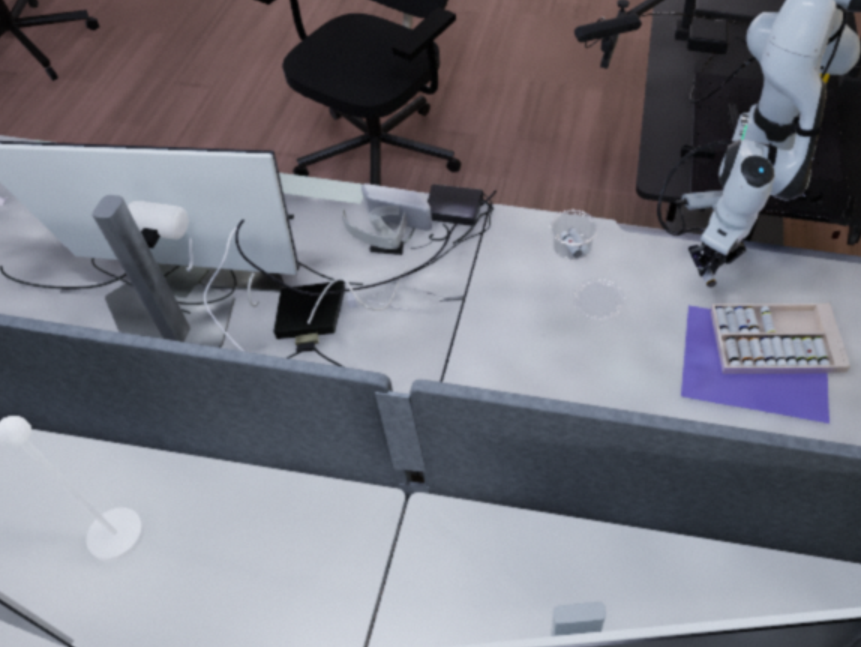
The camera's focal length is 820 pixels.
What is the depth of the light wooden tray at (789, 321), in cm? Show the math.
Real size: about 29.1 cm
Edges: (715, 338), (841, 338)
Size in pixels = 841 - 715 = 126 px
Depth = focal length * real size / size in pixels = 820 * 29.1 / 126 = 189.4 cm
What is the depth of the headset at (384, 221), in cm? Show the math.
Real size: about 17.2 cm
Edges: (366, 243), (411, 190)
Size in pixels = sqrt((411 - 366)^2 + (243 - 190)^2) = 70 px
Depth = focal length * real size / size in pixels = 820 * 17.2 / 70 = 201.5 cm
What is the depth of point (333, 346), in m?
1.866
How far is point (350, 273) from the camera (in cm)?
199.6
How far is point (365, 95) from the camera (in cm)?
277.9
